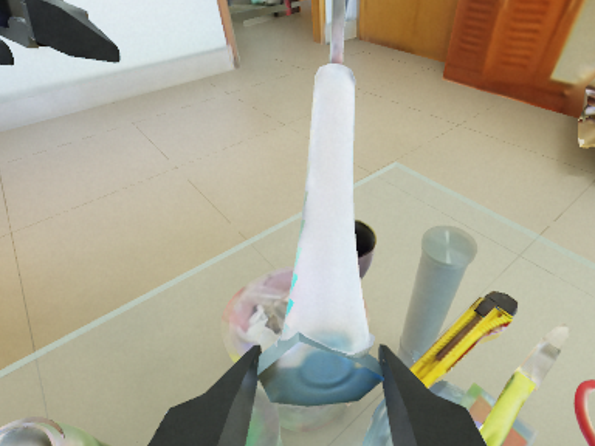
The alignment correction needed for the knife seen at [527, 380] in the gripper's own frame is 0.174 meters to the right and 0.129 meters down.
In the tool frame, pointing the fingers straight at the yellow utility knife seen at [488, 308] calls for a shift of 0.162 meters to the right and 0.089 meters down.
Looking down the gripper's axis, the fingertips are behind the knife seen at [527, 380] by 0.145 meters.
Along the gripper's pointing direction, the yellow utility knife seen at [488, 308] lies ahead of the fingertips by 0.198 meters.
